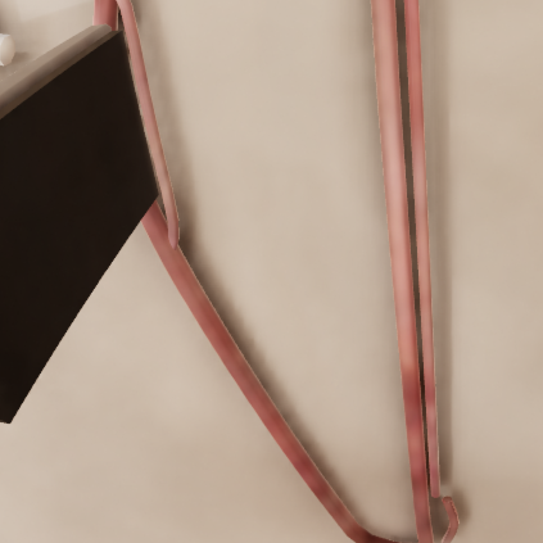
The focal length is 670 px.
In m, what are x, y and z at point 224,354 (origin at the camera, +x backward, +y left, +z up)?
(-0.174, 0.013, -0.022)

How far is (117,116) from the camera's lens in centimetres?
9.5

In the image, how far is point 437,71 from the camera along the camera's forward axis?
0.419 feet

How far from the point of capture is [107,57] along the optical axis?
90 mm

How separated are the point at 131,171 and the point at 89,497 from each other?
0.602ft

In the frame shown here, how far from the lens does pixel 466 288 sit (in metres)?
0.154

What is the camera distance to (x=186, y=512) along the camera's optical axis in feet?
0.762

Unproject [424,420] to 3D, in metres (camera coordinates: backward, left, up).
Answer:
(-0.180, -0.041, -0.042)

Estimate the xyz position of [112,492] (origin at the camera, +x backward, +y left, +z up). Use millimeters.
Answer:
(-237, 61, -82)

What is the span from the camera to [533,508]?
19.3cm

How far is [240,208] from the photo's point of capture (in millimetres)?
157

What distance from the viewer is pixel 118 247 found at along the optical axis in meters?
0.097

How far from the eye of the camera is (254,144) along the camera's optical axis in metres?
0.147
